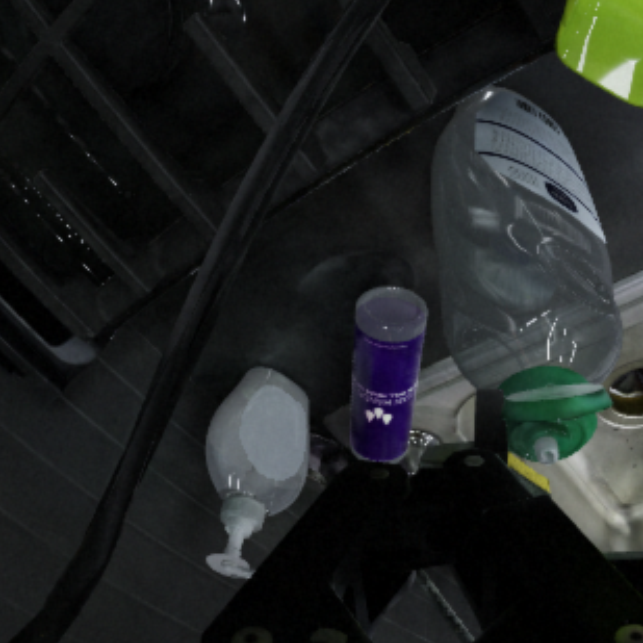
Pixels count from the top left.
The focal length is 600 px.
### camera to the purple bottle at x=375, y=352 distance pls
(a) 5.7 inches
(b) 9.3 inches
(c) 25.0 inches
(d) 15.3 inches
d

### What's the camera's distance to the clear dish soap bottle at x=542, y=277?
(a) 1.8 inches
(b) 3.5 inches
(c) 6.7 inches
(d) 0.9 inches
c

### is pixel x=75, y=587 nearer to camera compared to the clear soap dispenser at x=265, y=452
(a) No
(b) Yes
b

